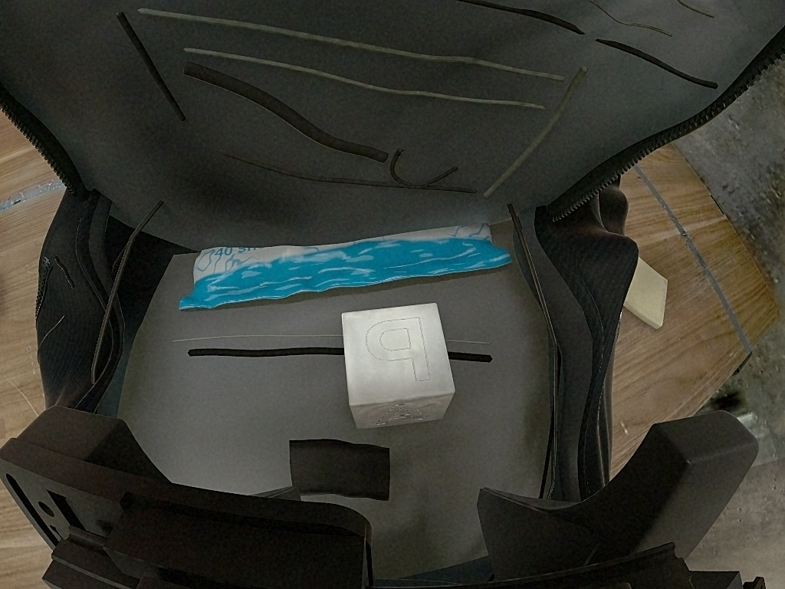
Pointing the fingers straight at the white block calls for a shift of 0.2 cm right and 2.4 cm up.
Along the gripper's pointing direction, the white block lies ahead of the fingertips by 5.7 cm.
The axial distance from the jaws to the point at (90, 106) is 4.2 cm.
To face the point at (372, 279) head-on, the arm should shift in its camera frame up.
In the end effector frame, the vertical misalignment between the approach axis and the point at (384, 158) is 12.6 cm up.
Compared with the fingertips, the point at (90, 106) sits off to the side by 13.6 cm left.
